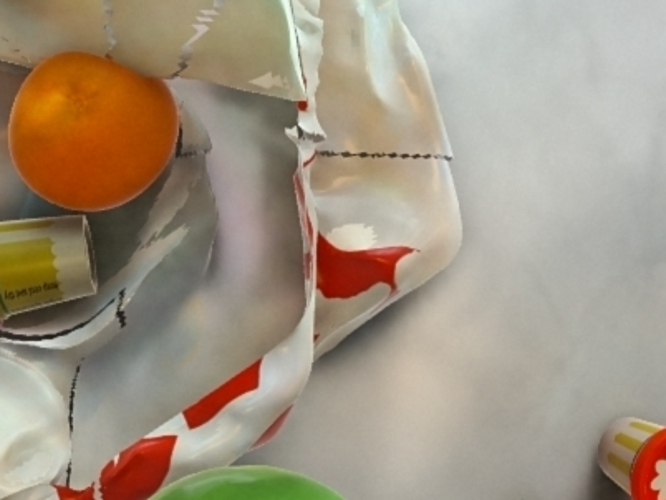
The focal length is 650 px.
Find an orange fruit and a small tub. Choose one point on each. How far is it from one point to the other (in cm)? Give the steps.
Orange fruit: at (60, 115), depth: about 23.5 cm
Small tub: at (24, 252), depth: about 26.2 cm
Gap in the image plane: about 5.6 cm
Depth gap = 26.2 - 23.5 = 2.7 cm
Distance = sqrt(gap in the image plane^2 + depth gap^2) = sqrt(5.6^2 + 2.7^2) = 6.2 cm
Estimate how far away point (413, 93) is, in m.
0.27
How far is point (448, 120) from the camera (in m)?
0.31
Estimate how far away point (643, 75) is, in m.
0.30
